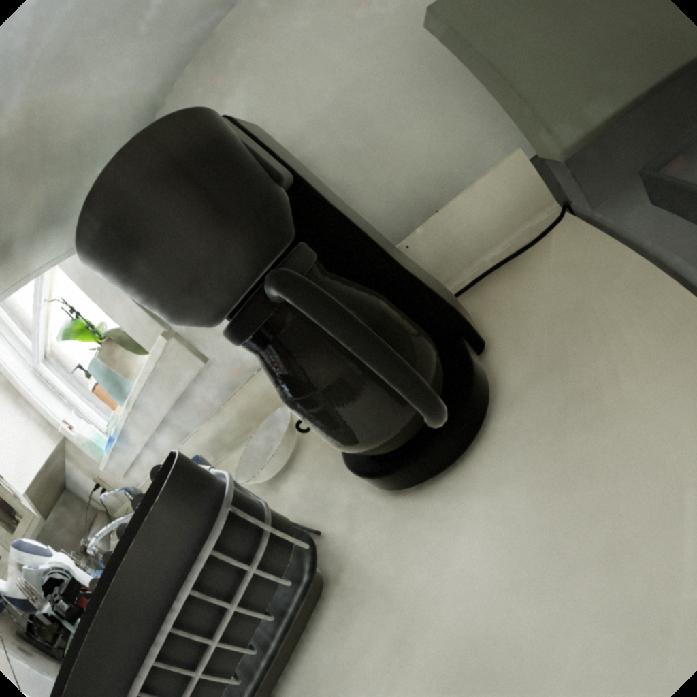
Please tell me the depth of the spot at pixel (x=390, y=475) as seen from the camera.
A) 23 centimetres
B) 7 centimetres
C) 12 centimetres
-> A)
Could you estimate how far the coffee maker near (x=348, y=332) is from the camera?
A) 8 centimetres
B) 14 centimetres
C) 26 centimetres
-> B)
depth from camera for the window sash near (x=41, y=288)
A) 63 centimetres
B) 32 centimetres
C) 124 centimetres
D) 245 centimetres
-> A)
How far does the camera sit from the white dish near (x=280, y=425)?
A) 29 centimetres
B) 87 centimetres
C) 50 centimetres
-> C)
How far is the potted plant near (x=120, y=356) from me, looking through this camera?
A) 202 centimetres
B) 133 centimetres
C) 57 centimetres
D) 87 centimetres
-> C)
I wonder if the dish rack near (x=198, y=674) is further away from the camera than the spot at pixel (x=411, y=499).
A) Yes
B) No
-> B)
How far does the spot at pixel (x=669, y=330) lie from the point of view of this shot?
A) 14 centimetres
B) 8 centimetres
C) 22 centimetres
-> A)
For this image, is the spot at pixel (x=178, y=359) less than 40 centimetres away from the camera?
A) Yes
B) No
-> B)
